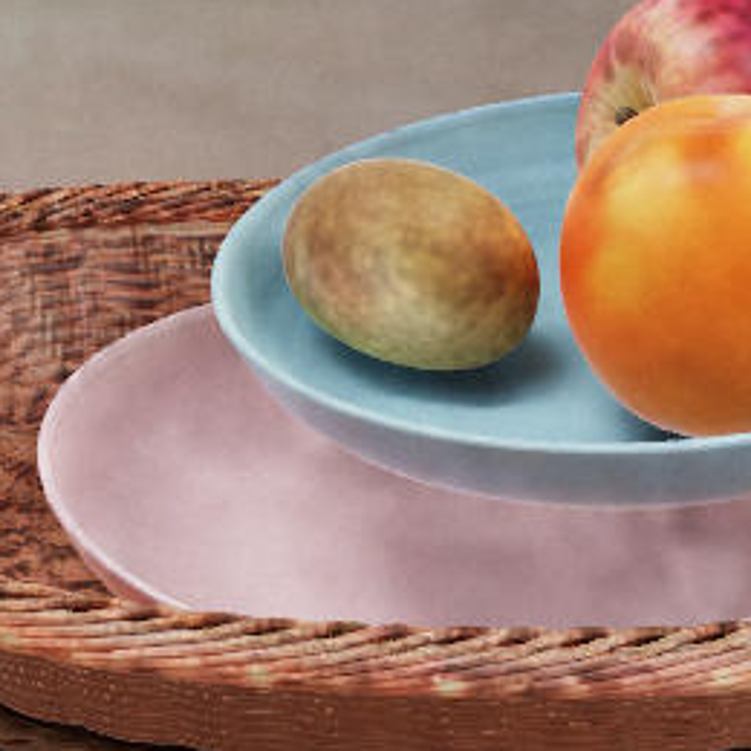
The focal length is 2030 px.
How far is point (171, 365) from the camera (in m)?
0.559
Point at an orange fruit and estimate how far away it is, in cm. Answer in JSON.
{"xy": [732, 293], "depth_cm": 41.4}
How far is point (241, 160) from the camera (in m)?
0.800
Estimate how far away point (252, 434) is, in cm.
56.0
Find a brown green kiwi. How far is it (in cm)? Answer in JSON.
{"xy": [457, 290], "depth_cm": 45.6}
